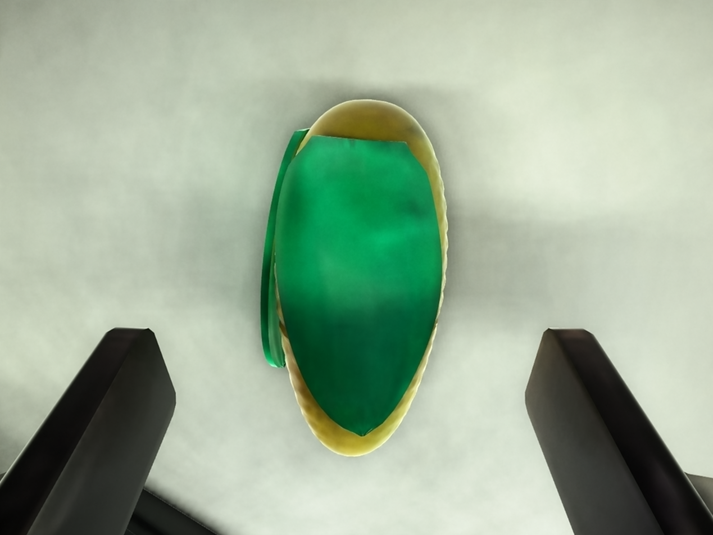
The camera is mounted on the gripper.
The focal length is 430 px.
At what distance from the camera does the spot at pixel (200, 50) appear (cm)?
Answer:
roughly 10.8 cm
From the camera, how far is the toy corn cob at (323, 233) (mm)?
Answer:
roughly 75 mm
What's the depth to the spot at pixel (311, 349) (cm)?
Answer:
roughly 8.2 cm
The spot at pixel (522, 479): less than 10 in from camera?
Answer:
yes
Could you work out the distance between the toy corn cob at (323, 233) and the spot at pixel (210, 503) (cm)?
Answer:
roughly 12.6 cm
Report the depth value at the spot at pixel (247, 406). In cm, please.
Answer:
roughly 13.7 cm
